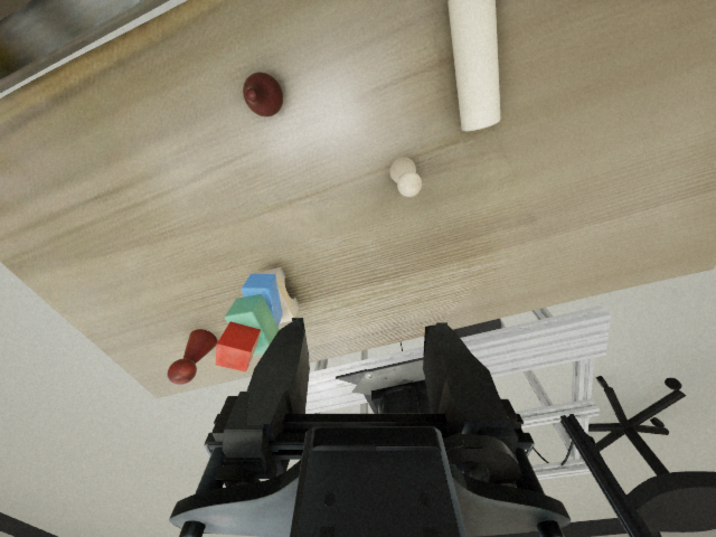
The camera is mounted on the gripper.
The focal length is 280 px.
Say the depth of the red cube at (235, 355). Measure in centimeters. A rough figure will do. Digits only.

25

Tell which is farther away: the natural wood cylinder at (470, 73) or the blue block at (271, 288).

blue block

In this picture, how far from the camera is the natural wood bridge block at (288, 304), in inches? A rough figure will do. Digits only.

13

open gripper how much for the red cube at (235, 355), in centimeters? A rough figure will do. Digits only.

3

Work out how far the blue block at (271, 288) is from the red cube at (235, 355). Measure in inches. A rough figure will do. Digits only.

3

